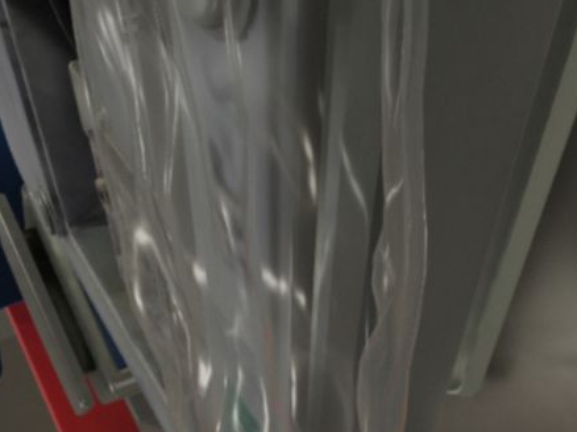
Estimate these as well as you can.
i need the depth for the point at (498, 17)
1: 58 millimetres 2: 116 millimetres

2

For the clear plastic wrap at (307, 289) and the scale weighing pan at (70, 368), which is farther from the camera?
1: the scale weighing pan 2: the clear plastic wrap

1

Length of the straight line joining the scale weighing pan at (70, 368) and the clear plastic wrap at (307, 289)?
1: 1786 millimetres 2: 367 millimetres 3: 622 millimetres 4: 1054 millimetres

3

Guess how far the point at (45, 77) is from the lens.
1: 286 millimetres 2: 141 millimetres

1

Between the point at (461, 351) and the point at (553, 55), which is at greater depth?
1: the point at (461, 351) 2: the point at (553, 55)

1

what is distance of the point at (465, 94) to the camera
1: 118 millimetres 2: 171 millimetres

1

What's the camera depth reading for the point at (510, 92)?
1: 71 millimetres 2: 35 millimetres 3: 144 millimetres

3

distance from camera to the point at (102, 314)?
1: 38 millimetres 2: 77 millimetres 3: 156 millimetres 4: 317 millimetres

4

